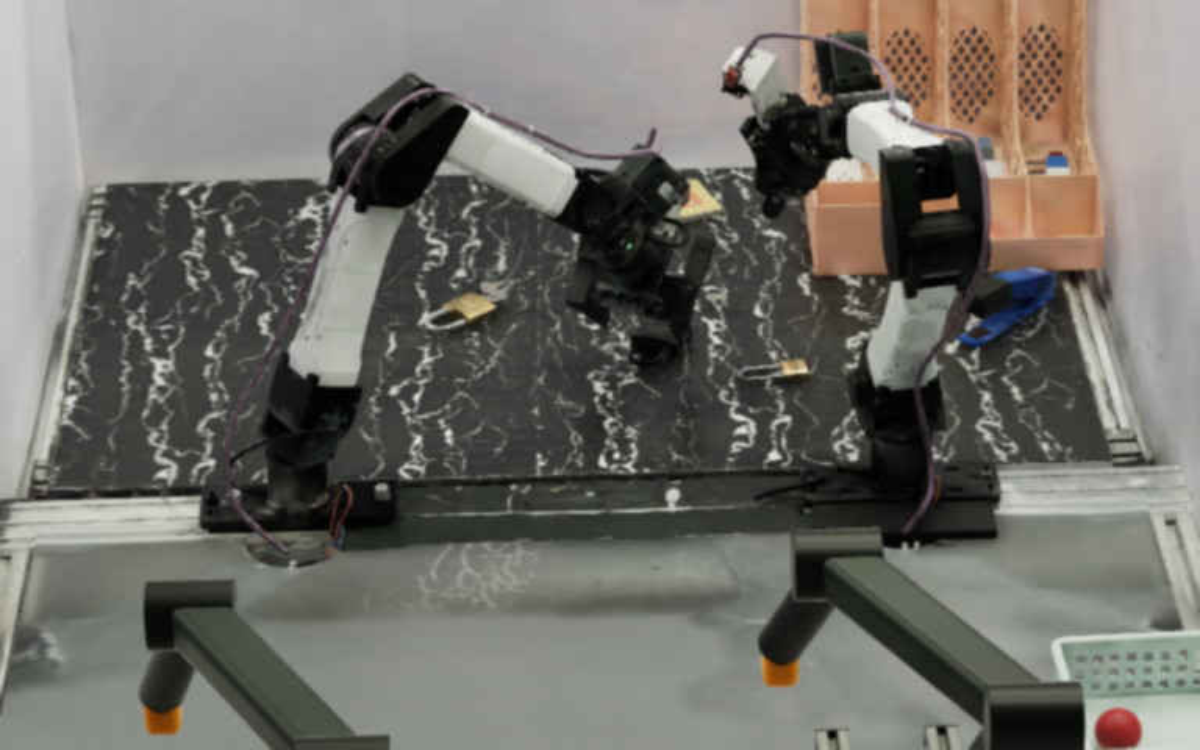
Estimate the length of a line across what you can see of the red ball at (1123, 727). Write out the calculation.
Actual size ~ 4.3 cm
Edge pixels: (1093, 729), (1141, 727)
Size in the image = sqrt((1141 - 1093)**2 + (729 - 727)**2) = 48 px
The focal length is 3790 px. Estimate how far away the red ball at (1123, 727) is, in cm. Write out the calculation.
Depth = focal length * actual size / size in the image = 3790 * 4.3 / 48 = 339.5 cm
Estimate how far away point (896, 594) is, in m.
3.02
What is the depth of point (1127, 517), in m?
3.83
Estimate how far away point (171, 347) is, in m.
4.17
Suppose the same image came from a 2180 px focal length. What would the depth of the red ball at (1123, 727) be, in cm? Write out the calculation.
Depth = focal length * actual size / size in the image = 2180 * 4.3 / 48 = 195.3 cm
